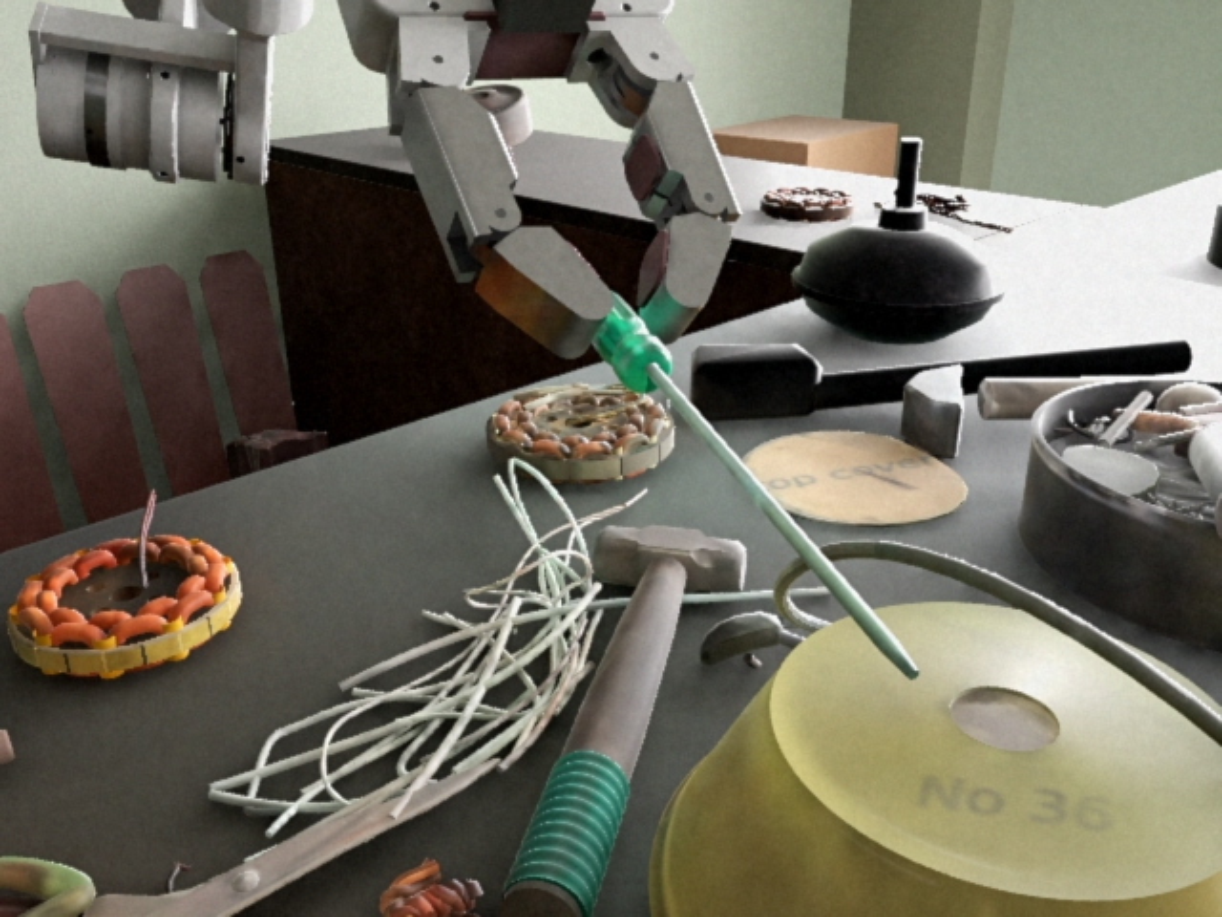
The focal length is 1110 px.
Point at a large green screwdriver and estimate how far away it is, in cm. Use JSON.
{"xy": [625, 337], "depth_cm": 46.3}
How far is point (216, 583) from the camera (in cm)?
57.5
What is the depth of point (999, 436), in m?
0.815
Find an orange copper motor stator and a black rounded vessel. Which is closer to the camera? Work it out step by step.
Orange copper motor stator: at (109, 589), depth ≈ 58.2 cm
Black rounded vessel: at (877, 298), depth ≈ 96.0 cm
Depths: 58.2 < 96.0
Closer: orange copper motor stator
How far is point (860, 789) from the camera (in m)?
0.322
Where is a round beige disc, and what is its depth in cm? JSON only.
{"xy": [846, 486], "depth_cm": 73.0}
